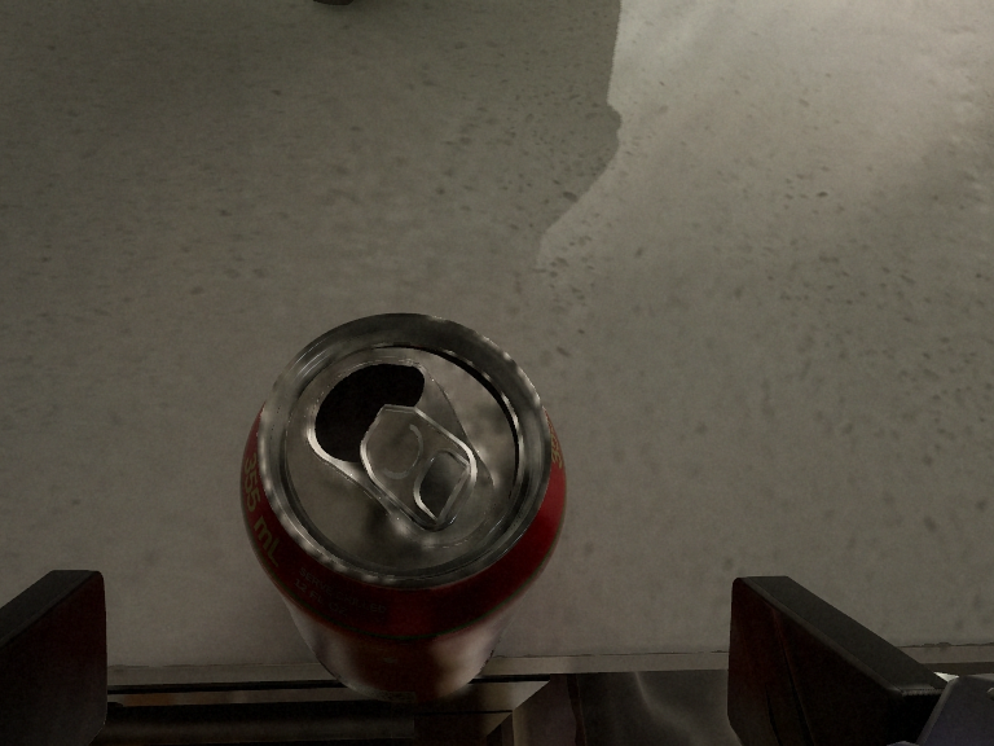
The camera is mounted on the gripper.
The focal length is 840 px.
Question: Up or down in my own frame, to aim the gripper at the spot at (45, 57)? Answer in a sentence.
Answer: For pointing at the spot at (45, 57), the required vertical shift in the gripper's own frame is up.

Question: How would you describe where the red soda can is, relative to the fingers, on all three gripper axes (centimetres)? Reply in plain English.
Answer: Looks like 1.0 cm to the left, 0.7 cm up and 1.9 cm forward.

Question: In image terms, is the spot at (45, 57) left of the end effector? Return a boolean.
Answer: True

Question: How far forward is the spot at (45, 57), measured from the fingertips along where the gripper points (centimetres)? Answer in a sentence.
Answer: The spot at (45, 57) is 25.1 cm ahead.

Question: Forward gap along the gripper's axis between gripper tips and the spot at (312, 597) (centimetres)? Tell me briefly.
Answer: Around 2.1 cm forward.

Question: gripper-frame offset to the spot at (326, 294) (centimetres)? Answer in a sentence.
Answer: In the gripper's own frame, the offset from the fingertips to the spot at (326, 294) is 3.2 cm to the left, 5.2 cm up and 18.7 cm forward.

